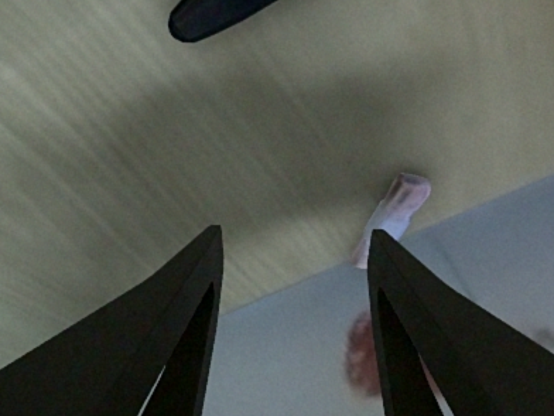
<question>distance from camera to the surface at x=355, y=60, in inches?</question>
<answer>The surface at x=355, y=60 lies at roughly 6.3 inches from the camera.</answer>
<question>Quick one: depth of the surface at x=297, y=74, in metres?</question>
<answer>The camera sees the surface at x=297, y=74 at a depth of 0.164 metres.</answer>
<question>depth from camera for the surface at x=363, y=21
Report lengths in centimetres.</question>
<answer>From where the picture was taken, the surface at x=363, y=21 is about 15.1 centimetres away.</answer>
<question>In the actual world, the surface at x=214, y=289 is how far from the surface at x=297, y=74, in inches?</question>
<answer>The segment joining the surface at x=214, y=289 and the surface at x=297, y=74 has a length of 3.6 inches.</answer>
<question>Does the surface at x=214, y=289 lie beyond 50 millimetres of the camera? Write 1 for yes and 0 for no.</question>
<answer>1</answer>
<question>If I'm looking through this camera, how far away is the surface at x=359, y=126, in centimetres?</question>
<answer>The surface at x=359, y=126 appears at a camera distance of 18.3 centimetres.</answer>
